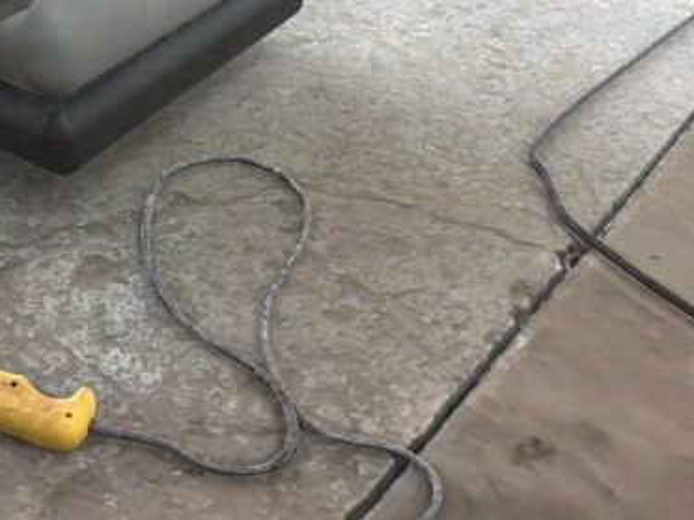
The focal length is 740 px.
[request] Next, the distance between pixel x=586, y=368 and the grey power cord @ x=280, y=392.
Options: 66.6 centimeters | 43.4 centimeters | 28.3 centimeters | 102.1 centimeters
[reply] 28.3 centimeters
[request] Camera distance of the grey power cord @ x=280, y=392?
Options: 118.3 centimeters | 57.6 centimeters
[reply] 57.6 centimeters
[request] How far back from the lens is pixel x=381, y=207?
Options: 18.9 centimeters | 39.1 centimeters | 9.1 centimeters | 81.1 centimeters
[reply] 81.1 centimeters
[request] What distance separates pixel x=381, y=207 from pixel x=396, y=386?
Options: 25.0 centimeters | 12.3 centimeters
[reply] 25.0 centimeters
[request] What depth does the camera see pixel x=396, y=386 at?
Options: 61.9 centimeters | 31.7 centimeters | 120.7 centimeters | 16.3 centimeters
[reply] 61.9 centimeters
[request] For my depth test, please say which of pixel x=219, y=258 and pixel x=415, y=101 is the farther object.
Options: pixel x=415, y=101 | pixel x=219, y=258
[reply] pixel x=415, y=101
[request] Which is closer: pixel x=217, y=88, pixel x=402, y=0?
Options: pixel x=217, y=88 | pixel x=402, y=0
[reply] pixel x=217, y=88
